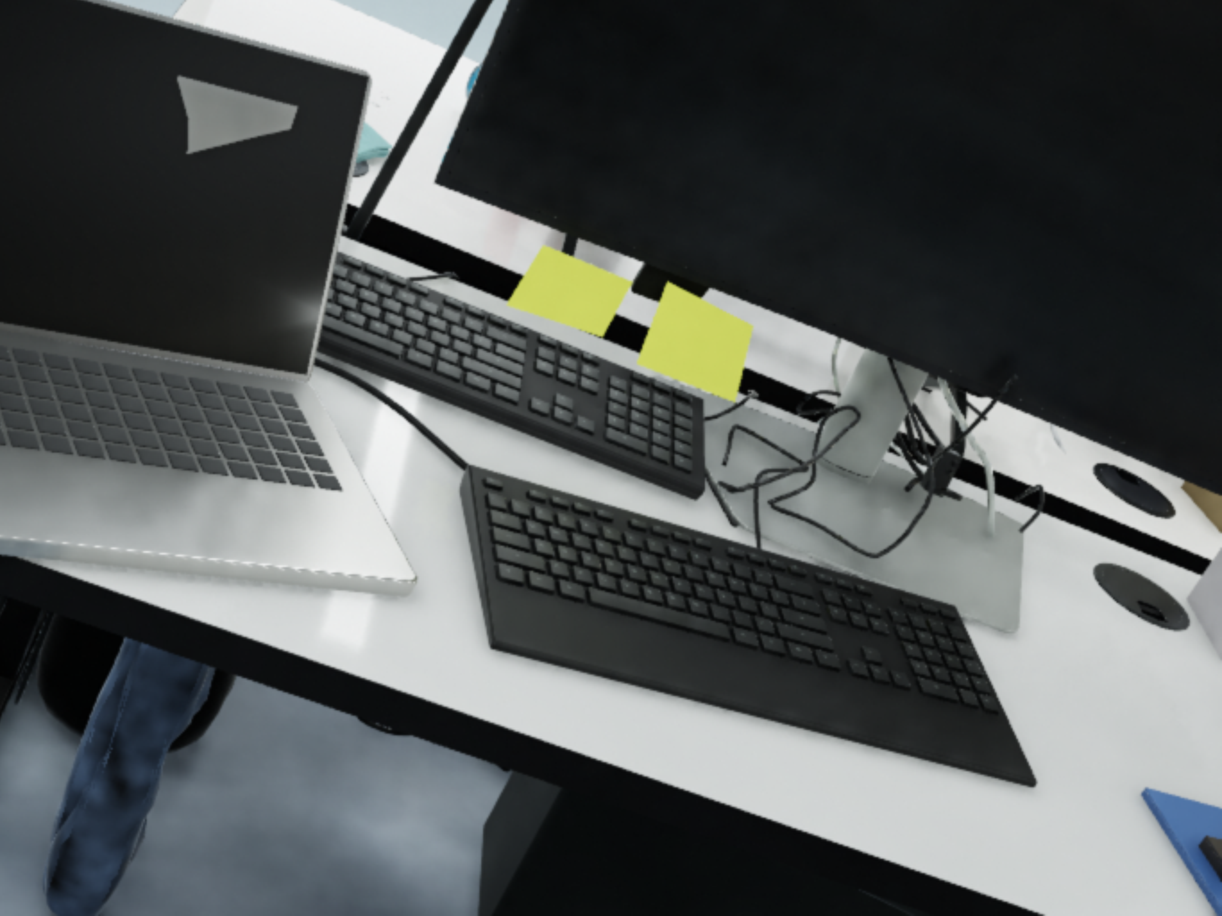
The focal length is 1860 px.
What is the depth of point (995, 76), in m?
1.327
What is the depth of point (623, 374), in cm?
146.6
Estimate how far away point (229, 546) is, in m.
1.057
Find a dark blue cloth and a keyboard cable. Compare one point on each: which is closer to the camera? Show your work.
Dark blue cloth: pixel (118, 786), depth ≈ 180.3 cm
Keyboard cable: pixel (356, 380), depth ≈ 132.3 cm
Comparison: 132.3 < 180.3
Closer to the camera: keyboard cable
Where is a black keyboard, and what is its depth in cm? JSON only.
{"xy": [670, 432], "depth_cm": 142.7}
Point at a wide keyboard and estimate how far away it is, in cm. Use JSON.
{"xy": [798, 657], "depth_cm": 122.1}
